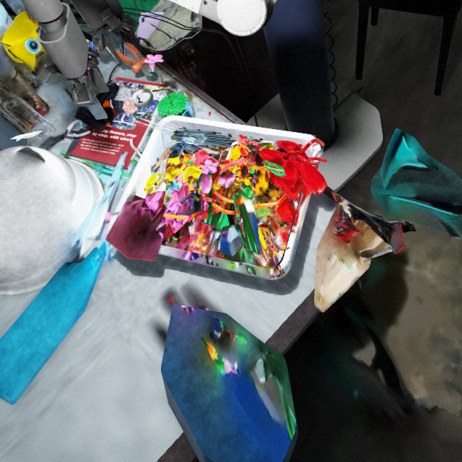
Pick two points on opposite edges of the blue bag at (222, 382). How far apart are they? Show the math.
Physical size ≈ 20.8 cm
Edges: (164, 382), (290, 382)
Size in the image = 290 - 164 = 126 px
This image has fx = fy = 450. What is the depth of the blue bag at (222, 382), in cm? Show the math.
Distance from the camera = focal length * physical size / size in the image = 450 * 20.8 / 126 = 74.3 cm
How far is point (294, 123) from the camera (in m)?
1.587
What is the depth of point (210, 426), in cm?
70.5
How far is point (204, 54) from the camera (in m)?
1.669
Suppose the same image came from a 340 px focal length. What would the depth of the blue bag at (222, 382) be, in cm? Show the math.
Distance from the camera = focal length * physical size / size in the image = 340 * 20.8 / 126 = 56.1 cm
